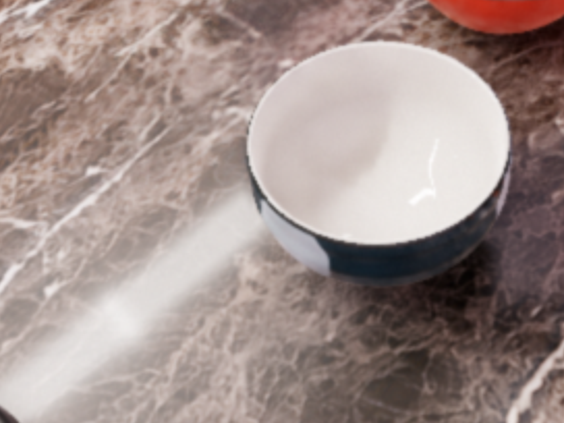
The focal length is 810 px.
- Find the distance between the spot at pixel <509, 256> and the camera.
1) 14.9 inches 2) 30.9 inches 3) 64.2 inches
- 1) 14.9 inches
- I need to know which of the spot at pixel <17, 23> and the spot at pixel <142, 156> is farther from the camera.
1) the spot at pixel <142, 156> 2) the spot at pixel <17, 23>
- 2) the spot at pixel <17, 23>
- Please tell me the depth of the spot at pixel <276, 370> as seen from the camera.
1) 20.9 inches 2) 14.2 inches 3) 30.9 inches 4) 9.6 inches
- 2) 14.2 inches
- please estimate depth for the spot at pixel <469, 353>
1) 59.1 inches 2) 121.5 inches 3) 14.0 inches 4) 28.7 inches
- 3) 14.0 inches
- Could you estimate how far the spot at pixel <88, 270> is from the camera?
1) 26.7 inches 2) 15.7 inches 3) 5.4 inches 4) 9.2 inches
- 2) 15.7 inches
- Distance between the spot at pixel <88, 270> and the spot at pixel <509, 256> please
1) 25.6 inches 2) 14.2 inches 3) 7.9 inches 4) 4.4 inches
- 3) 7.9 inches
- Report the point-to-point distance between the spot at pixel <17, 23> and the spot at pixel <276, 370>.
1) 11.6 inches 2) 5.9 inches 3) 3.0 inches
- 1) 11.6 inches
